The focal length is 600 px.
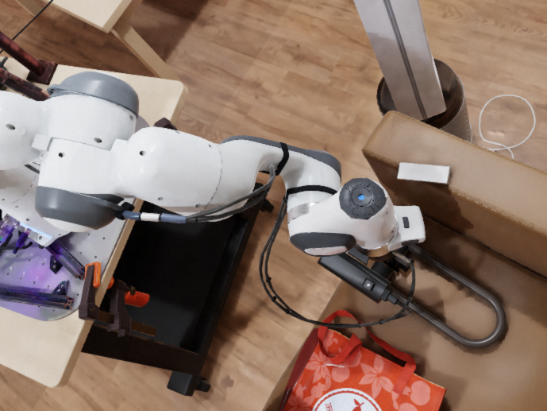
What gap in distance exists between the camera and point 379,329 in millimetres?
1211

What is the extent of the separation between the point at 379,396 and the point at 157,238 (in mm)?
981

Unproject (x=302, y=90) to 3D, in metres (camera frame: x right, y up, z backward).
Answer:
(0.101, 0.396, -2.063)

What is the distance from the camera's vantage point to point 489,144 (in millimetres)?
1753

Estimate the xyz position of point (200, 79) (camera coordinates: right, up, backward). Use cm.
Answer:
(-27.4, 47.4, -225.2)

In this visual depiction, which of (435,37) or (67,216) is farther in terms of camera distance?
(435,37)

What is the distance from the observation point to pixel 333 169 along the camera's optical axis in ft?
3.337

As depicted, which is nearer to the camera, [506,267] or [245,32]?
[506,267]

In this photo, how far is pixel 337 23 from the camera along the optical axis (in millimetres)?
2107

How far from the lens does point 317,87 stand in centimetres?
204.5

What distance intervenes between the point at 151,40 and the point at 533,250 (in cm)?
182.8

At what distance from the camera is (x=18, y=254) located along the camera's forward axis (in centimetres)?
127.5

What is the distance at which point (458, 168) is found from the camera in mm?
1035

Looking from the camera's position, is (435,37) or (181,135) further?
(435,37)

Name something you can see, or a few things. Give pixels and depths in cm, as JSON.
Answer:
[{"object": "black lock", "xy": [471, 344], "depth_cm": 113.5}]

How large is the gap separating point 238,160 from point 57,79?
79.2 centimetres

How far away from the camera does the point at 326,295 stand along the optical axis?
5.829 ft

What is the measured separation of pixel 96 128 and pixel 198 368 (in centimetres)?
110.7
